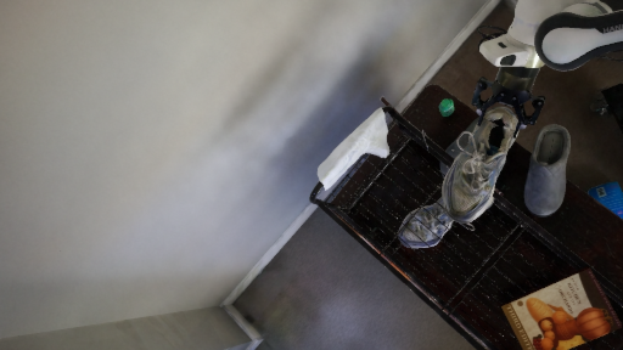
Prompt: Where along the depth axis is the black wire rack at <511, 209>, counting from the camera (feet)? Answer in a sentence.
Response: From the viewpoint of this photo, the black wire rack at <511, 209> is 4.4 feet away.

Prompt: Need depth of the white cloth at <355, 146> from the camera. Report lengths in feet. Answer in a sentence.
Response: The white cloth at <355, 146> sits 4.5 feet from the camera.

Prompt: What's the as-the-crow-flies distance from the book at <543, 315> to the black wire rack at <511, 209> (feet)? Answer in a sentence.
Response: Measured in 3D, the distance from the book at <543, 315> to the black wire rack at <511, 209> is 0.8 feet.

